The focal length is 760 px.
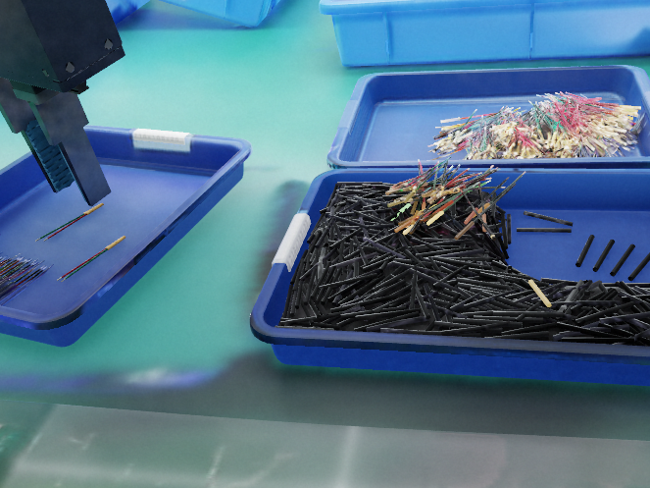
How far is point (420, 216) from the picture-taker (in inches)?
16.00

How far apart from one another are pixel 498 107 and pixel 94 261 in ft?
1.070

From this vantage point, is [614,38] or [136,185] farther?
[614,38]

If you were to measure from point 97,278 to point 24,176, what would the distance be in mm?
149

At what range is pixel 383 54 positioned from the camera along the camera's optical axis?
69.8 centimetres

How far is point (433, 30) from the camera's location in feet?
2.215

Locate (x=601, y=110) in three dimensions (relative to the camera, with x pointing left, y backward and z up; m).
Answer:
(-0.189, -0.517, 0.091)

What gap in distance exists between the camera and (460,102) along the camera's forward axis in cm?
60.6

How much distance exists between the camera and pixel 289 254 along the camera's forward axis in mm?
400

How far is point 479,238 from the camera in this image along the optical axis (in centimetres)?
40.1

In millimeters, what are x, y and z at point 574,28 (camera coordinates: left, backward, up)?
(-214, -651, 185)

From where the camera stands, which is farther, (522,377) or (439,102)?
(439,102)

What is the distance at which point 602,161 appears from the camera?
17.76 inches

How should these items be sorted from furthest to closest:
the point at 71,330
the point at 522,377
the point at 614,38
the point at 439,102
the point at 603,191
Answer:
the point at 614,38 → the point at 439,102 → the point at 603,191 → the point at 71,330 → the point at 522,377

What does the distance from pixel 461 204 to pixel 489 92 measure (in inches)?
7.99

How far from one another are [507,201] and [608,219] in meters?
0.058

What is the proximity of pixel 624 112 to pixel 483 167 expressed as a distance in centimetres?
12.1

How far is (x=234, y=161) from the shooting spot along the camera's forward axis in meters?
0.508

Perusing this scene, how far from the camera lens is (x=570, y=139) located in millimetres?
484

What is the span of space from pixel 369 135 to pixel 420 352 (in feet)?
0.901

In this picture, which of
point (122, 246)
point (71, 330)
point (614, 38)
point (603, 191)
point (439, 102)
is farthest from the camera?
point (614, 38)

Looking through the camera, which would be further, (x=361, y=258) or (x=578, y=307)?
(x=361, y=258)

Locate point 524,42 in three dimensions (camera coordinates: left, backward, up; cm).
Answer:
(-17.5, -66.6, 17.7)
